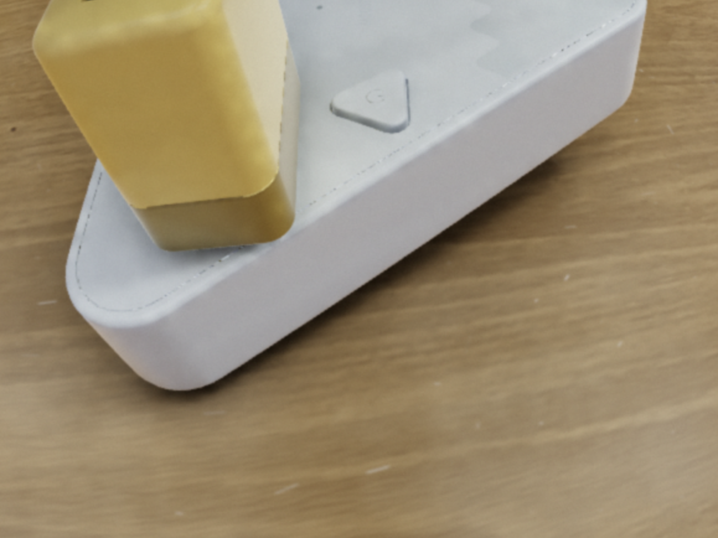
How far is the white triangular power strip at <407, 101> from where the picture was taken (millimeters)?
118
Quick check: how far is the white triangular power strip at <407, 101> from the yellow plug at <216, 132> (millimeters)?
47
what is distance of the point at <578, 11> to the camera
I need it in millimeters.
124
how far away is the point at <409, 57> from the camera in this shot
I need it in millimeters.
123
Let me check the distance from the point at <3, 289> to the point at <24, 82>. I need it in millimeters.
69
What is the depth value of the yellow plug at <216, 132> (millimeters)?
82
As seen in the photo, which lies farther from the camera: the point at <568, 19> or the point at <180, 309>?
point at <568, 19>
Under 200 millimeters from the camera, the point at <537, 445>? Return a boolean.
true
